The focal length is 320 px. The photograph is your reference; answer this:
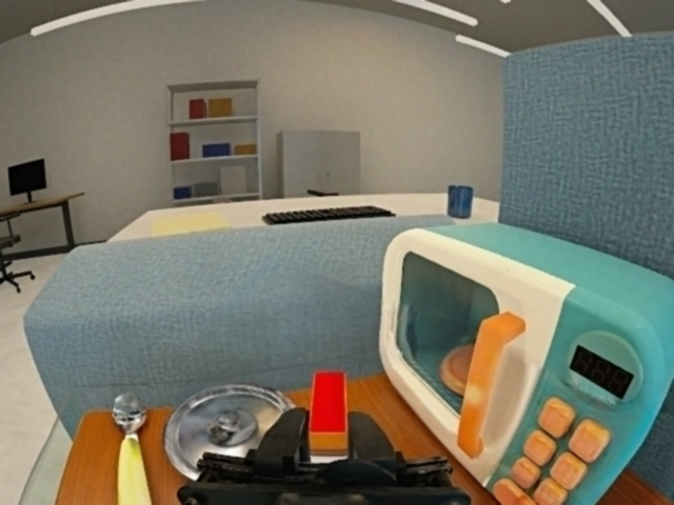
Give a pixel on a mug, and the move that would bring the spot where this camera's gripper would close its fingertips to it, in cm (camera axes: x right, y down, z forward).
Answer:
[455,208], offset (36.1, -22.3, 75.9)

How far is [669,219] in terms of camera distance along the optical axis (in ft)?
0.408

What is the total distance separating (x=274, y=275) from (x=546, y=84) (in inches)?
12.99

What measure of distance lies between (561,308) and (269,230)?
0.334 metres

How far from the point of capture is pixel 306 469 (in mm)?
104

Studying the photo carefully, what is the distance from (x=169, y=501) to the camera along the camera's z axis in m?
0.143

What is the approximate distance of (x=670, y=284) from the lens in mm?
108

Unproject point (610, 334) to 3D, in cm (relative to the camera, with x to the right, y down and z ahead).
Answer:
(10.7, 3.2, 8.9)

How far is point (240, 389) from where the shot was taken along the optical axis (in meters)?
0.227

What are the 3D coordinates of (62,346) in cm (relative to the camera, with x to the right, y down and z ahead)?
(-30.8, 10.6, 25.0)

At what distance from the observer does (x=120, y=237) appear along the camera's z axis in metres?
0.712

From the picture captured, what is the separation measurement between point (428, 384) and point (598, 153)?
8.98 inches

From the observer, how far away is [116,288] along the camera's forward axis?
0.288m

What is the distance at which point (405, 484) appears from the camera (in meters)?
0.098

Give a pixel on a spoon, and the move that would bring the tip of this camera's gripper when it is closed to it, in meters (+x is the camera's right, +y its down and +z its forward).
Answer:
[132, 417], offset (-0.174, 0.051, 0.064)

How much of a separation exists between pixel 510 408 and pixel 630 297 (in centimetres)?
8.8

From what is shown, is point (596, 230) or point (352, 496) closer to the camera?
point (352, 496)

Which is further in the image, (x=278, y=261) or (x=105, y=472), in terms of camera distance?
(x=278, y=261)
